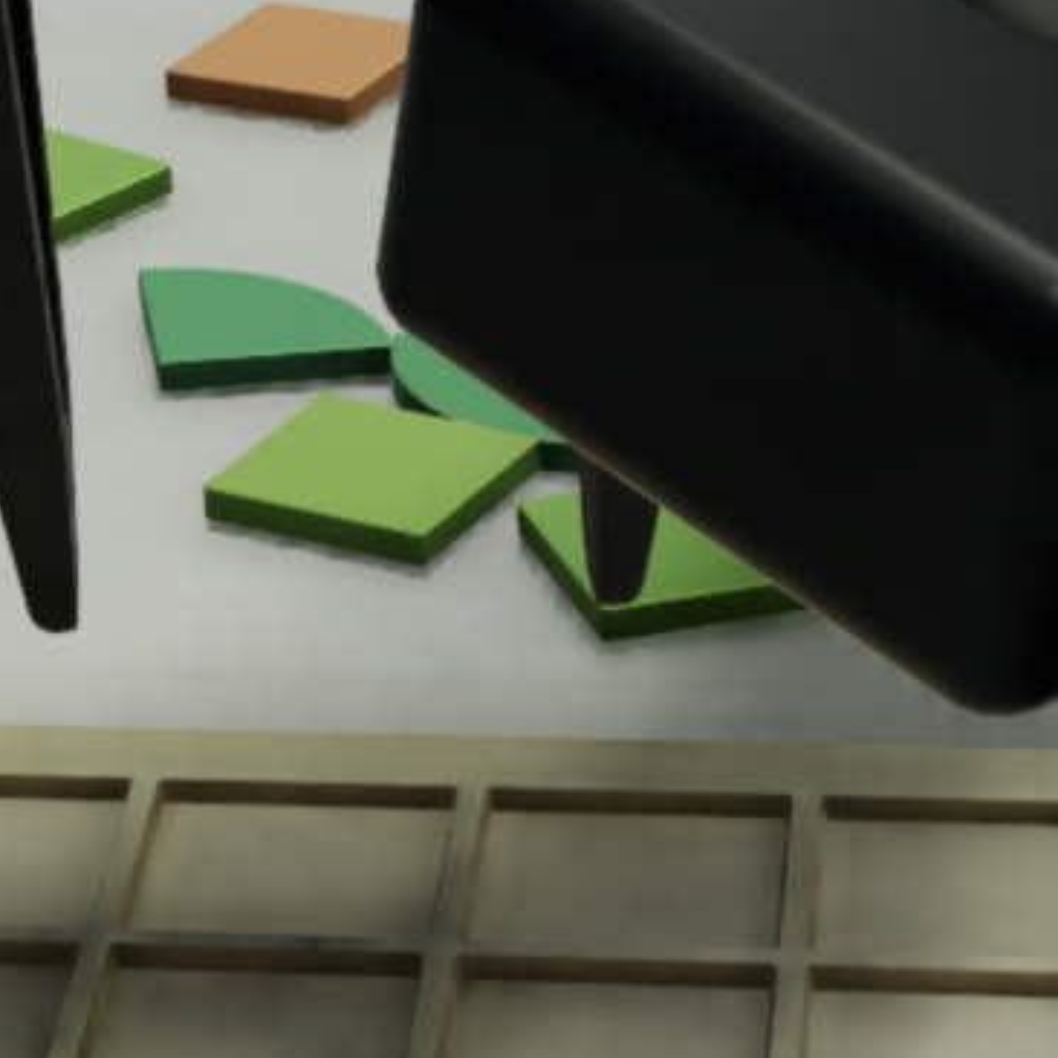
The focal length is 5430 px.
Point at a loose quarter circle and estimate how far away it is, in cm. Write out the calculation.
Location: (276, 319)
Opposite edges: (148, 330), (386, 330)
Size in pixels = 386 − 148 = 238 px
Real size ≈ 2.6 cm
Depth = focal length × real size / size in pixels = 5430 × 2.6 / 238 = 59.3 cm
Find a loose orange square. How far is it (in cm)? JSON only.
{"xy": [368, 59], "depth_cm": 66.1}
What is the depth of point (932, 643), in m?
0.234
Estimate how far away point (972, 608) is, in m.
0.232
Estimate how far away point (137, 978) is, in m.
0.461
